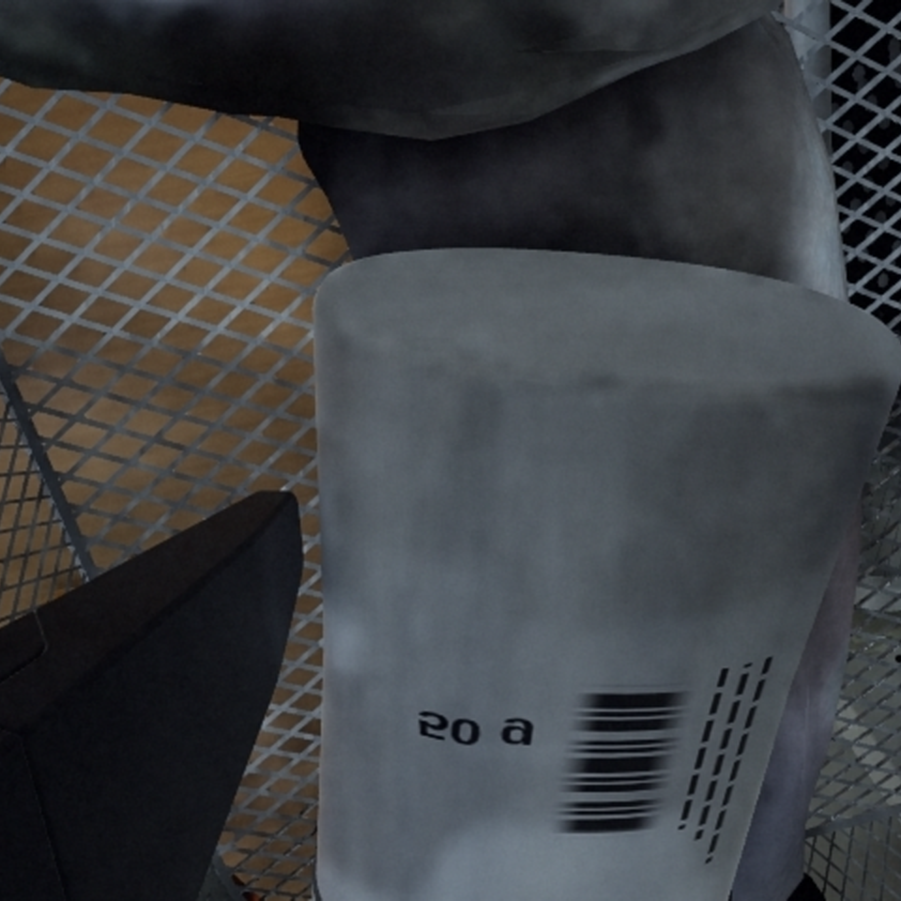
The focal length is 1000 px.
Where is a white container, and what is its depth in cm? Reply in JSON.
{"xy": [616, 520], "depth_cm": 9.1}
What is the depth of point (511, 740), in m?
0.105
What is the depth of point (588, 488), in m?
0.089
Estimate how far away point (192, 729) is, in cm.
8.6
